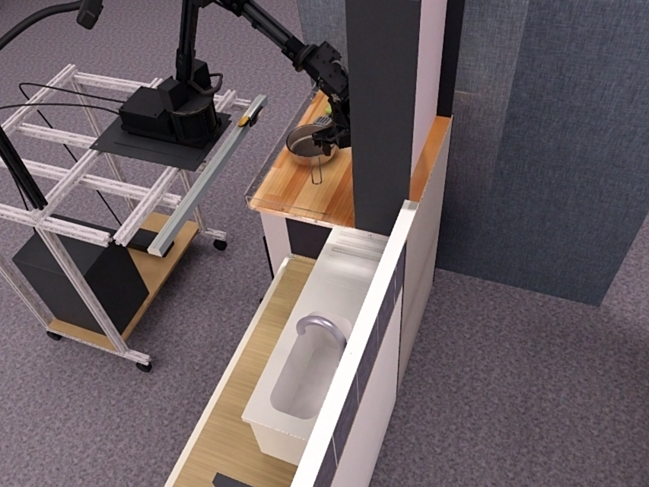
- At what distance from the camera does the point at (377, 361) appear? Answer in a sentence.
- It's roughly 98 cm from the lens.
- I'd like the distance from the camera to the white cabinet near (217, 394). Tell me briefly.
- 93 cm from the camera.
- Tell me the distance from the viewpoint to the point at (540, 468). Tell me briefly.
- Estimated at 129 cm.
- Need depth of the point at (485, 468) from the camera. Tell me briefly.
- Looks like 130 cm.
